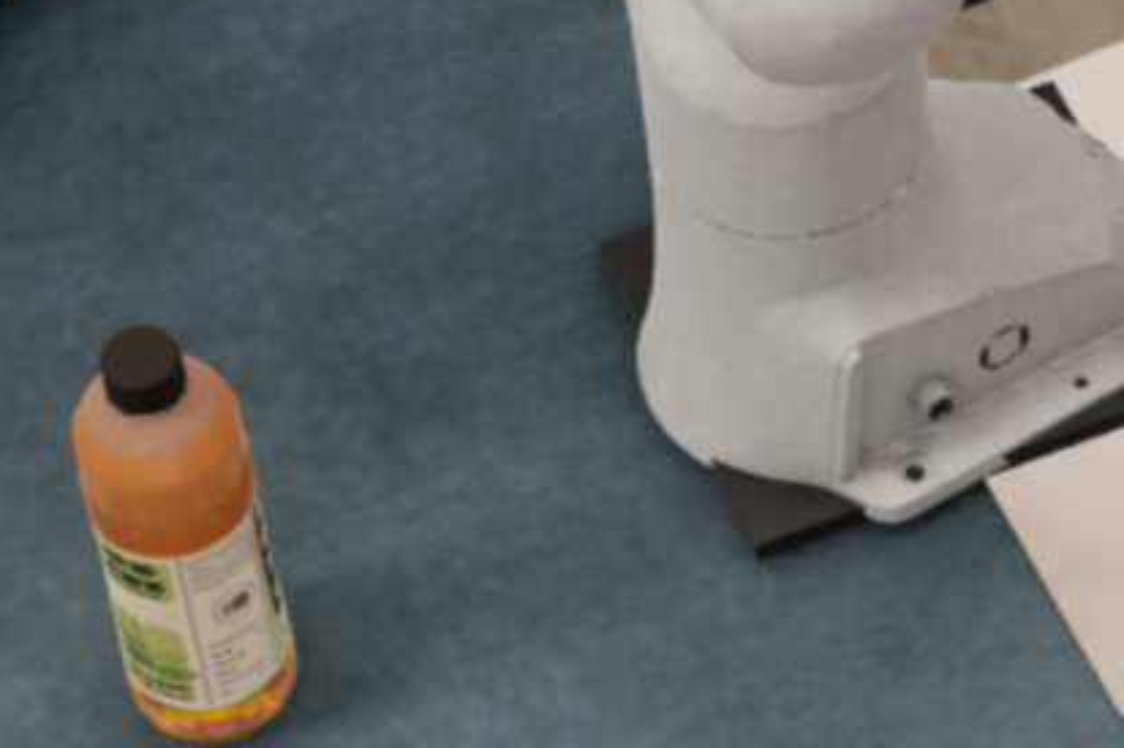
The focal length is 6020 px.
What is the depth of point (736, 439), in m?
2.40
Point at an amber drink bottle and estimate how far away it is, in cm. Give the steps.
Position in the image: (208, 548)
Endpoints: (103, 571), (266, 535)
Apparent size = √((266 − 103)² + (571 − 535)²) = 167 px
Physical size ≈ 6.4 cm
Depth = focal length × physical size / apparent size = 6020 × 6.4 / 167 = 230.7 cm
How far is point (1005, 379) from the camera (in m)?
2.40
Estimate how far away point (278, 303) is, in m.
2.52
